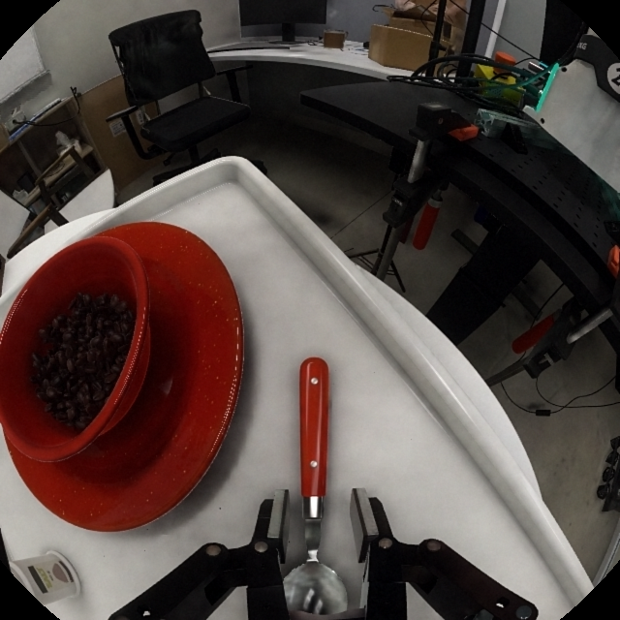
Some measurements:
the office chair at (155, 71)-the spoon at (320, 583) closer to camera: the spoon
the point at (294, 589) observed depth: 4 inches
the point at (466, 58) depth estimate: 9 inches
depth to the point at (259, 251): 9 inches
